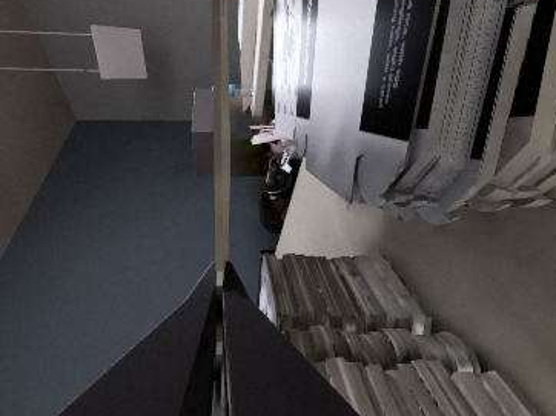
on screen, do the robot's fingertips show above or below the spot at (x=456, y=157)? below
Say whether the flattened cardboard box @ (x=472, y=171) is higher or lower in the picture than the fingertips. higher
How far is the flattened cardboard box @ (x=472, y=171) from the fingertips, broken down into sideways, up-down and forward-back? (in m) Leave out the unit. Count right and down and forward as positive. [0.125, -0.028, 0.037]
